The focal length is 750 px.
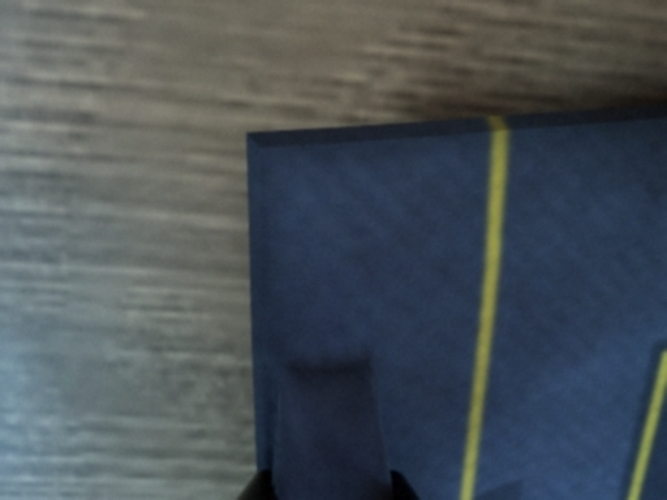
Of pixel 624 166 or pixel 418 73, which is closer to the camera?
pixel 624 166

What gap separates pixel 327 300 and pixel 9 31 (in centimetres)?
6.9

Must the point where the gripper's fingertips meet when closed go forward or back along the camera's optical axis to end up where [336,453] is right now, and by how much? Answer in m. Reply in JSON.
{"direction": "back", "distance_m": 0.018}

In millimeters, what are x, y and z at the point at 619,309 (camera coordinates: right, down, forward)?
(41, 9, 108)

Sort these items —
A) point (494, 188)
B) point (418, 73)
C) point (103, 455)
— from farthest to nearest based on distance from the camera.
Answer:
point (103, 455), point (418, 73), point (494, 188)

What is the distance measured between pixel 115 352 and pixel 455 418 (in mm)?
65

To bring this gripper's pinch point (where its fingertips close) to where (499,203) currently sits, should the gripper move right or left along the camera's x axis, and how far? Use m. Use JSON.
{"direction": "right", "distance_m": 0.021}

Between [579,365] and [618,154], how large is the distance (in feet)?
0.105

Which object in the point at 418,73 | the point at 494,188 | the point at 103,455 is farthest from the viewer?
the point at 103,455

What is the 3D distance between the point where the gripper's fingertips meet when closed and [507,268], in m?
0.038

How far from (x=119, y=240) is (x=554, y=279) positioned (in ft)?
0.234

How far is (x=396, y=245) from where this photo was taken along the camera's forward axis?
0.285 ft

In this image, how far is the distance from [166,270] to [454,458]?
0.058m

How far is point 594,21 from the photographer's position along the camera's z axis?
0.121 meters

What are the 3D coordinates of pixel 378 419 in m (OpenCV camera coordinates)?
(0.005, 0.018, 0.080)

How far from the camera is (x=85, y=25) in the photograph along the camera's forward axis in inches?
4.52

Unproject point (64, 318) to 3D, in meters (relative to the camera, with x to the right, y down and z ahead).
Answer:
(-0.047, 0.012, 0.131)

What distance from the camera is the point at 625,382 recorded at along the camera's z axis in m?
0.115

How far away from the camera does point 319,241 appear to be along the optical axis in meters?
0.085

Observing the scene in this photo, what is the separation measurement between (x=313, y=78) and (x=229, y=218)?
0.027m

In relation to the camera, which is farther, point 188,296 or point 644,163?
point 188,296

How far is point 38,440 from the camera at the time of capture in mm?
139

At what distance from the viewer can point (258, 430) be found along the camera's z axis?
89 mm

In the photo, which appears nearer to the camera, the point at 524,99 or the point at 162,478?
the point at 524,99

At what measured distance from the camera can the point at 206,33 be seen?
117 mm

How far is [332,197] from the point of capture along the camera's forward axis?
0.278ft

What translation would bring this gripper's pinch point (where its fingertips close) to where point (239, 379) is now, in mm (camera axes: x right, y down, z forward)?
(-17, -9, 45)
